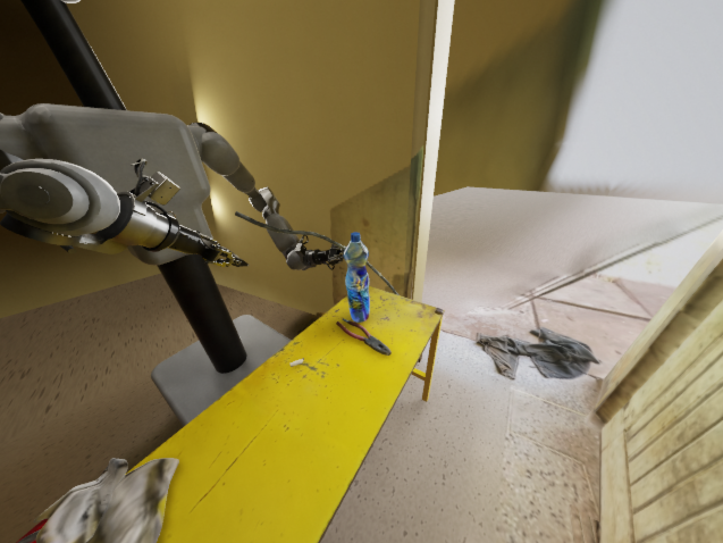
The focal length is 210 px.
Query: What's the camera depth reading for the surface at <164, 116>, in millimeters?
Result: 554
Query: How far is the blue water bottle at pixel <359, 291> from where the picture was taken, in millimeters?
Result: 680
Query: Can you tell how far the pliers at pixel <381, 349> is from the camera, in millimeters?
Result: 628
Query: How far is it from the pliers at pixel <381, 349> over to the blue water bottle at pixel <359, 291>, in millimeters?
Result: 185
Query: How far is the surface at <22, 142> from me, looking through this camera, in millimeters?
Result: 413
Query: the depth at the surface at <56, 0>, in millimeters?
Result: 406
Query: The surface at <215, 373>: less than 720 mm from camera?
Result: no
